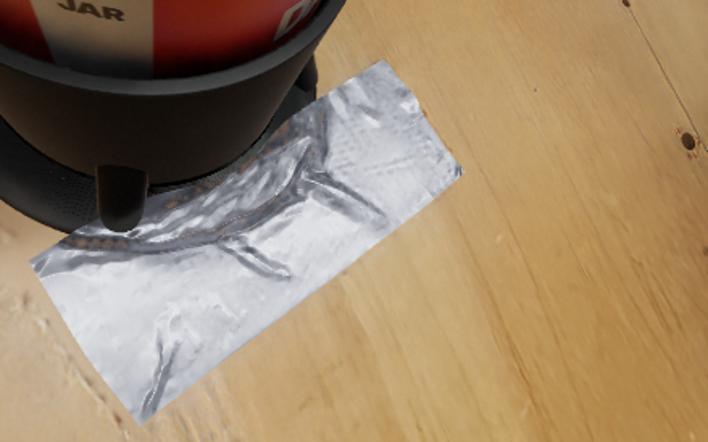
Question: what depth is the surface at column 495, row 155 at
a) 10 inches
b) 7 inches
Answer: b)

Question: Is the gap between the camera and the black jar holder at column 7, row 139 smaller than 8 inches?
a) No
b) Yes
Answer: b)

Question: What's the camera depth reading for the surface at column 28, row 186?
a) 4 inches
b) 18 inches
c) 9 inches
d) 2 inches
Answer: a)

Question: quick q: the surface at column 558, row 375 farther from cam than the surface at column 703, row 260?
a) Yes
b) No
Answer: b)

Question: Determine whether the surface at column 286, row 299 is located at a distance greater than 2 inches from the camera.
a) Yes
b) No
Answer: a)

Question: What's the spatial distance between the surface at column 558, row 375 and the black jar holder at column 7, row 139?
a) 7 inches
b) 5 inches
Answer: a)

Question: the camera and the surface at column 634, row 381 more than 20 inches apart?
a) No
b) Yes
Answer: a)

